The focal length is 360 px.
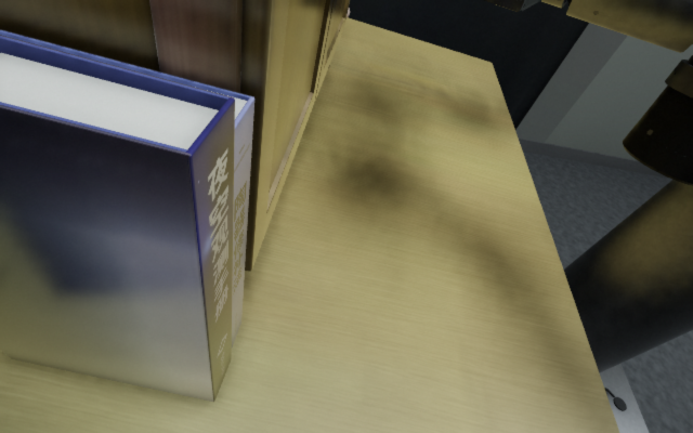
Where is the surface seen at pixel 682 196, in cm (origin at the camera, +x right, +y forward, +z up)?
(39.9, 42.5, 2.4)

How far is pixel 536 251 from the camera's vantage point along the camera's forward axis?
519mm

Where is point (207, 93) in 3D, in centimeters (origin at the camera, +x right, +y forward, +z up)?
(-5.2, 13.4, 4.6)

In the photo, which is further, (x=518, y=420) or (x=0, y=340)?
(x=518, y=420)

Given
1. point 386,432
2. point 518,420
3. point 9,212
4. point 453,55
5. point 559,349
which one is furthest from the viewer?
point 453,55

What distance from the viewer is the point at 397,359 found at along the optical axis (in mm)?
361

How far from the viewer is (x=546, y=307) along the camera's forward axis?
1.485ft

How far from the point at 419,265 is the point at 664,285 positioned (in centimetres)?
30.4

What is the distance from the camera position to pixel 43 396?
0.276 m

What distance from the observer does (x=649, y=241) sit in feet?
1.490

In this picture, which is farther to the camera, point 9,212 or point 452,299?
point 452,299

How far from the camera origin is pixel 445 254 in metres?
0.473

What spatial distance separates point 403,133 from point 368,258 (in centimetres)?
29.8

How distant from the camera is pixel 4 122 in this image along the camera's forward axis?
11.1 centimetres

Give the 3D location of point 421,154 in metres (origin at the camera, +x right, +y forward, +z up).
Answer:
(0.129, 0.616, 0.107)

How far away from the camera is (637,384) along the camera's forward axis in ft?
4.232

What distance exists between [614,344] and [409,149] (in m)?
0.425

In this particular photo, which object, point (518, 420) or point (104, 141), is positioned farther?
point (518, 420)

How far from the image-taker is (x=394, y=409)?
329 millimetres

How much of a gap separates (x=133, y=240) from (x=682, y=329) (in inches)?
25.12

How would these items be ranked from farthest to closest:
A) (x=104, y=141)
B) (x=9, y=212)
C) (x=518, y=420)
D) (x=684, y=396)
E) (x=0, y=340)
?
1. (x=684, y=396)
2. (x=518, y=420)
3. (x=0, y=340)
4. (x=9, y=212)
5. (x=104, y=141)

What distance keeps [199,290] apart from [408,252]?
1.072 ft

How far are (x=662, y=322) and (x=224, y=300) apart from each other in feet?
1.821
